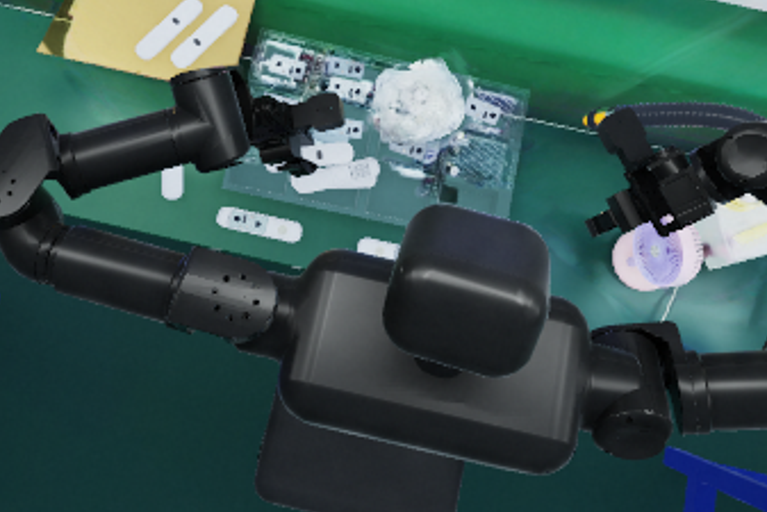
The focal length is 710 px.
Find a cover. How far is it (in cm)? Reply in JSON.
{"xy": [192, 51], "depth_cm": 131.7}
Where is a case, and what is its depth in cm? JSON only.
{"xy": [369, 171], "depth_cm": 126.6}
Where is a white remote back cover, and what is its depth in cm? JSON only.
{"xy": [146, 46], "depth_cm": 131.7}
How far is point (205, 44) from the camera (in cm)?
132.1
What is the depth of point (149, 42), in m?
1.319
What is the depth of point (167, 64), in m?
1.316
